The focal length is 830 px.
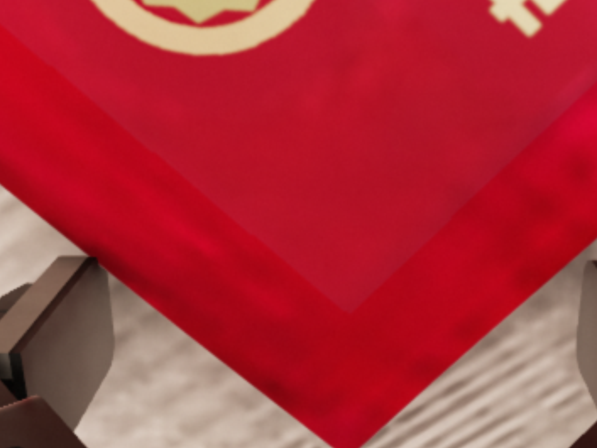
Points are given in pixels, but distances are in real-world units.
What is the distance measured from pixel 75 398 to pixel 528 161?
0.270 ft

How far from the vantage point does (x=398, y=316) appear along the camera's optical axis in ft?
0.475

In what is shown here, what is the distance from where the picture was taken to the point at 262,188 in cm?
13.9

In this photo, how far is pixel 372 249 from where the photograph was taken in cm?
14.1

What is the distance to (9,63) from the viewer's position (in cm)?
13.6

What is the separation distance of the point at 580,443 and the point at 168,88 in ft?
0.279

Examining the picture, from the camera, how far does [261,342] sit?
0.149 m

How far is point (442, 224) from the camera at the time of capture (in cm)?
13.8

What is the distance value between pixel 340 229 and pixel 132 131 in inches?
1.48

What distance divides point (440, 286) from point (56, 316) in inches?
2.45

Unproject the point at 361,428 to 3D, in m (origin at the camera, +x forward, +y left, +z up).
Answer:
(0.153, -0.012, -0.038)

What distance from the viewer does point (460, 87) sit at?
0.426ft

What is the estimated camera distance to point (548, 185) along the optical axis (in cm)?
13.4

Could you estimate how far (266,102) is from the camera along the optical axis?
13.4cm

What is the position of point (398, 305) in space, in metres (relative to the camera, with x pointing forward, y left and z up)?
(0.144, -0.018, -0.014)

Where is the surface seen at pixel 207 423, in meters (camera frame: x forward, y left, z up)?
(0.170, 0.018, -0.040)

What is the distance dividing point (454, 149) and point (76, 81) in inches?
2.41
